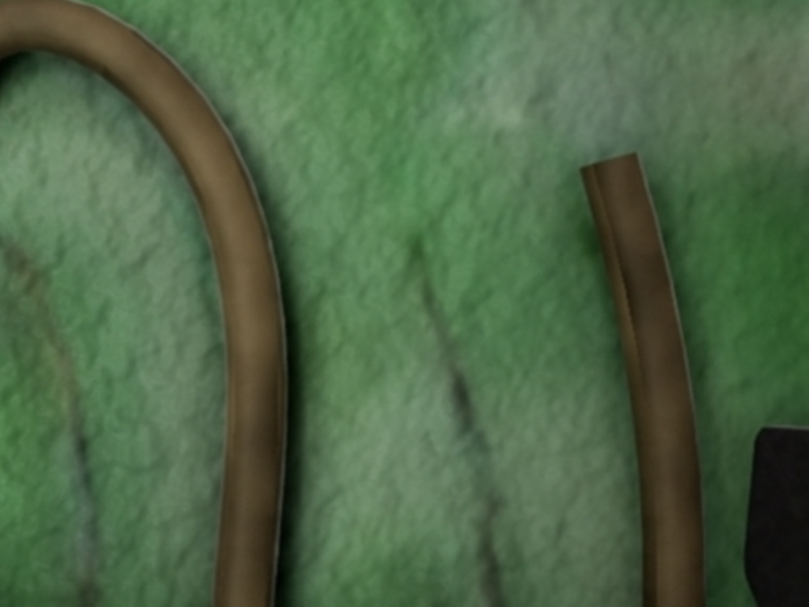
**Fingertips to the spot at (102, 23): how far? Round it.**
2 in

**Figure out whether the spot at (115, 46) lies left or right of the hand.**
Left

